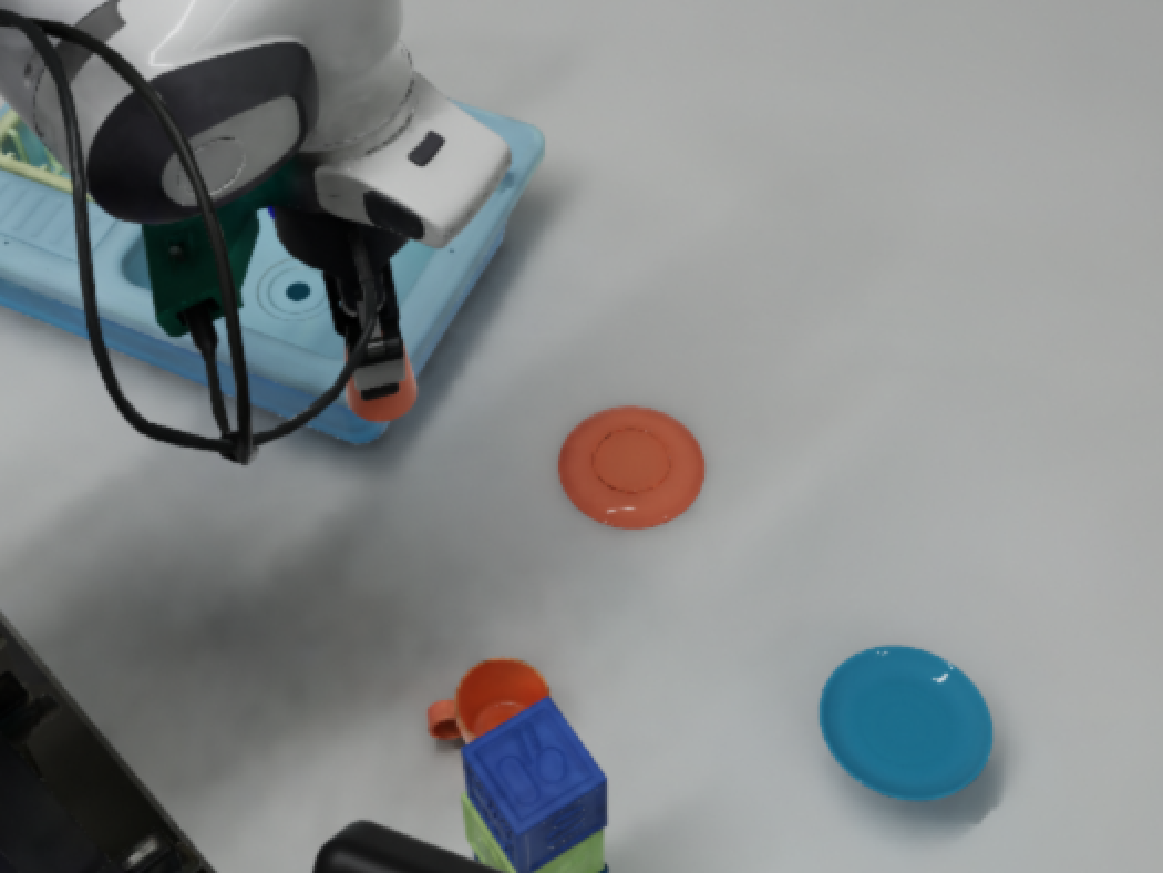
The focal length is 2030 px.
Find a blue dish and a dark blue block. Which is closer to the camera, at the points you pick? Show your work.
Blue dish: pixel (873, 701), depth ≈ 119.2 cm
Dark blue block: pixel (550, 772), depth ≈ 100.1 cm
Compare the depths: 100.1 < 119.2
Answer: dark blue block
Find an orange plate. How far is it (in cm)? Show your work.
Pixel: (614, 481)
Opposite edges: (558, 467), (703, 467)
Size in the image = 703 - 558 = 145 px
Physical size ≈ 9.7 cm
Distance = focal length * physical size / size in the image = 2030 * 9.7 / 145 = 135.8 cm
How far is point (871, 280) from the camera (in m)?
1.46
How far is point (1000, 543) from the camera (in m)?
1.30
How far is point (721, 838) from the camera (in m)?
1.19
